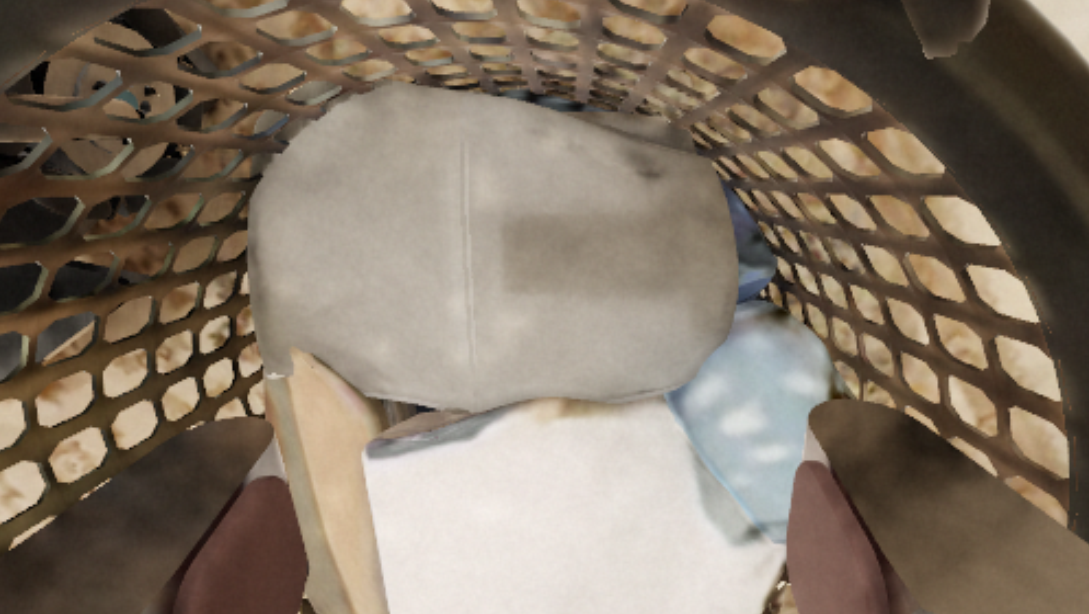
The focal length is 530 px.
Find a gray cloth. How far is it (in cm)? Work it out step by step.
Position in the image: (456, 286)
Edges: (247, 224), (737, 286)
Size in pixels = √((737 − 247)² + (286 − 224)²) = 494 px
True size ≈ 26.3 cm
Distance from the camera = focal length × true size / size in pixels = 530 × 26.3 / 494 = 28.2 cm
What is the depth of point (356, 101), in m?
0.25
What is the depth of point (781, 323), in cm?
29.0
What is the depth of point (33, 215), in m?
0.42
